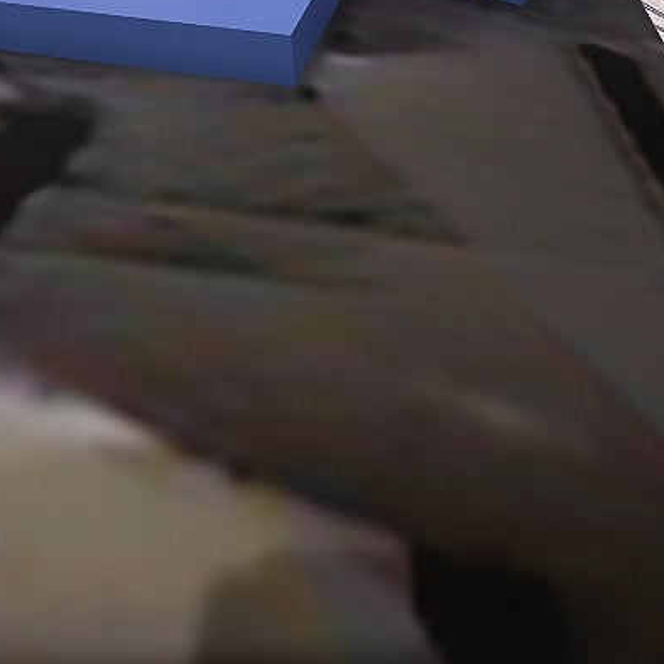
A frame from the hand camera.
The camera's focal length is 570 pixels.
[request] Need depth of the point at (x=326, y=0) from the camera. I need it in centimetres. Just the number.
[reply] 15
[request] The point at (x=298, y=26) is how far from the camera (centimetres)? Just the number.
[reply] 14
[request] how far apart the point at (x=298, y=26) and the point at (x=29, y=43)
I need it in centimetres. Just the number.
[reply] 7
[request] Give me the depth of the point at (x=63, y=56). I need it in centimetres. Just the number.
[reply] 15
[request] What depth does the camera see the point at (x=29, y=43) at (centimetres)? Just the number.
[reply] 15
